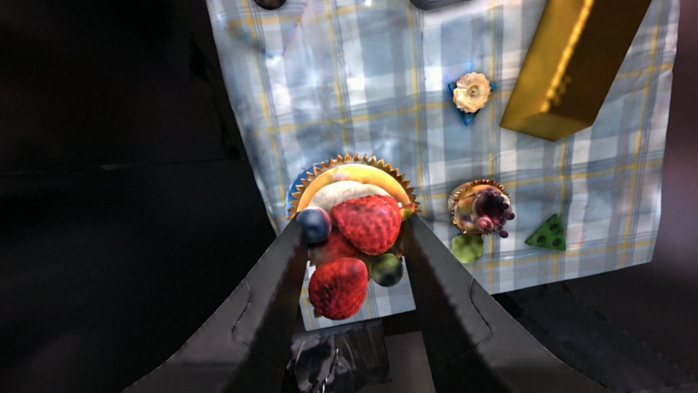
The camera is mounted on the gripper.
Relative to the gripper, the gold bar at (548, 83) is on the right.
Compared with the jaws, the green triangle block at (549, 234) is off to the right.
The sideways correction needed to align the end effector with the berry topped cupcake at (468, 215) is 13.4 centimetres to the right.
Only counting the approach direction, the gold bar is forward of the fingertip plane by 17.2 centimetres.
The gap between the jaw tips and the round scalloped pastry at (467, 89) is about 23.5 centimetres.
